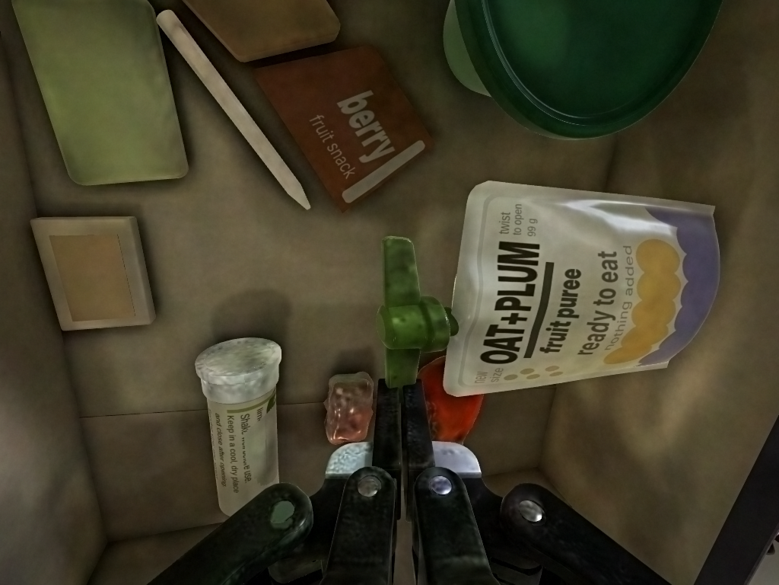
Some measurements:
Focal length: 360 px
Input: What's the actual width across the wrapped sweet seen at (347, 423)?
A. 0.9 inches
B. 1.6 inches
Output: A.
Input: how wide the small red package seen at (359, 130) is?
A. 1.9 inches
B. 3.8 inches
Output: A.
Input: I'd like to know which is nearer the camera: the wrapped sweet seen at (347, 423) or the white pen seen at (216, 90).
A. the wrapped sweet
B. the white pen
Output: B.
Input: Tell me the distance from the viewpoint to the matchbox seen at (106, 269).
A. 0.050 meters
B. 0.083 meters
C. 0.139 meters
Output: C.
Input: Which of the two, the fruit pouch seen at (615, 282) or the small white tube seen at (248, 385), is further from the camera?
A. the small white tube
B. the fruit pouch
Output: A.
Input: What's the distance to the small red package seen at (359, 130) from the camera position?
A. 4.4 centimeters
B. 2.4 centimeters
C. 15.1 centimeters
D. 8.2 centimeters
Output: C.
